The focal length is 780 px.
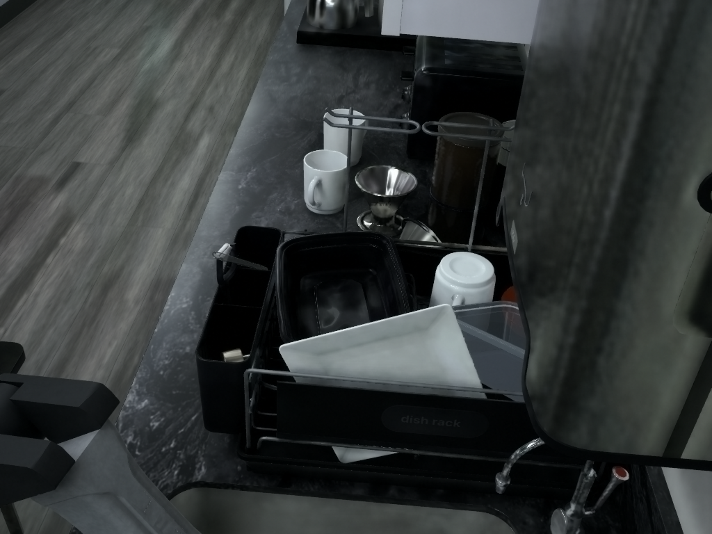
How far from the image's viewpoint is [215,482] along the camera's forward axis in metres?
0.893

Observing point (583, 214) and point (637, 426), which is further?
point (637, 426)

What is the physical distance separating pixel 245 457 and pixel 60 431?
290mm

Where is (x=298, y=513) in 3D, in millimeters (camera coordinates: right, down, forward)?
(-67, 288, 916)

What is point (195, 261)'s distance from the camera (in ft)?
4.055

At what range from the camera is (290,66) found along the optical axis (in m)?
1.922

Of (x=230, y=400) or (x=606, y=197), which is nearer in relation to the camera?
(x=606, y=197)

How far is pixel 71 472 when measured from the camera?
1.840ft

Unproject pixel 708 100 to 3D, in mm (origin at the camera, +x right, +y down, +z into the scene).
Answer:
(170, -81, 379)

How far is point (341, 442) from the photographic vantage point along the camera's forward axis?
856 mm

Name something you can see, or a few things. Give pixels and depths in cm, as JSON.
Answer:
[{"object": "steel coffee dripper", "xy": [376, 185], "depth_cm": 135.1}]

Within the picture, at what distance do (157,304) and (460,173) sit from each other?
1.564 metres

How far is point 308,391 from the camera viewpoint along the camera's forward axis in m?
0.815

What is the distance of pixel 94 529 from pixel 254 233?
50.9 centimetres

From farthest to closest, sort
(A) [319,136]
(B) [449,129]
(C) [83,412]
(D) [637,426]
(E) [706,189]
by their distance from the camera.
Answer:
1. (A) [319,136]
2. (B) [449,129]
3. (C) [83,412]
4. (D) [637,426]
5. (E) [706,189]

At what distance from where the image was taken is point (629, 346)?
47.0cm

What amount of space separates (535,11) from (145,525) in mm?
594

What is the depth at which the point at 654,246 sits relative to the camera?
429mm
